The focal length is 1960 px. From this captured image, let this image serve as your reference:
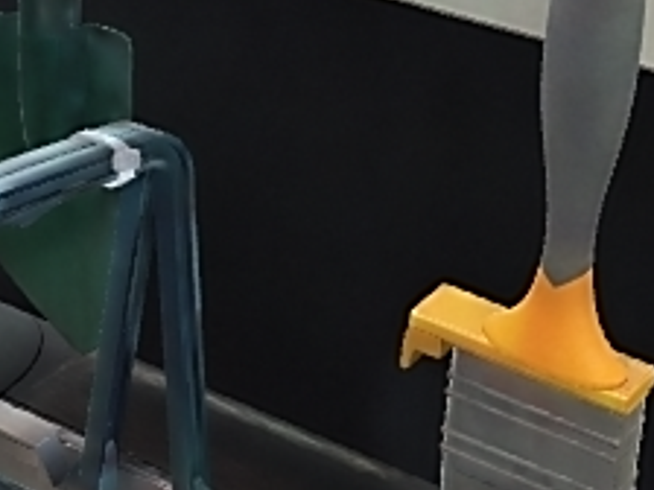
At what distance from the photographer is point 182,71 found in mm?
783

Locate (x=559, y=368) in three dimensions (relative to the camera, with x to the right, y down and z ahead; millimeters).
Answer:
(54, 29, 451)

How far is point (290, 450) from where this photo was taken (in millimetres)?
830

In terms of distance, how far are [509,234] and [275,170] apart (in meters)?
0.109

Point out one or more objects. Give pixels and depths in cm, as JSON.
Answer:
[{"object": "green trowel", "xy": [16, 86], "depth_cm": 56.1}]

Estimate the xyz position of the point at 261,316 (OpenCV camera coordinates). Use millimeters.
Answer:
(-27, 30, 818)

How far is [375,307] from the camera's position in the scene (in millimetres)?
774

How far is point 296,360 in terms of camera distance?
816 mm

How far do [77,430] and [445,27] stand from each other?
26.4 centimetres

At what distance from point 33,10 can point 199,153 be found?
262mm

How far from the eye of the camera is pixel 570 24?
16.47 inches

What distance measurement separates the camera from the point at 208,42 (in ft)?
2.513

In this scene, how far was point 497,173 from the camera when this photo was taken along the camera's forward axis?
70.4cm

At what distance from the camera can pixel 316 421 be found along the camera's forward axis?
0.825 meters
